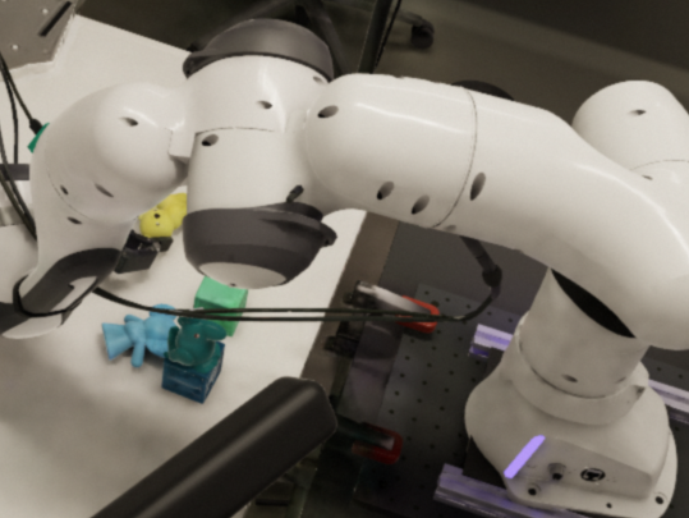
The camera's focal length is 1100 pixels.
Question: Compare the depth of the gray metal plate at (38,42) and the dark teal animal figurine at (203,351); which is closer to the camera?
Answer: The dark teal animal figurine

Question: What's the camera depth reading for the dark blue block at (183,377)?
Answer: Approx. 1.25 m

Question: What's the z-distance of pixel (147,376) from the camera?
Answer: Approx. 1.29 m

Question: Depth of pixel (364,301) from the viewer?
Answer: Approx. 1.24 m

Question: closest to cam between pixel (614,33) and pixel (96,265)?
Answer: Pixel (96,265)

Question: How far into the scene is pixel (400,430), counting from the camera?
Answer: Approx. 1.16 m

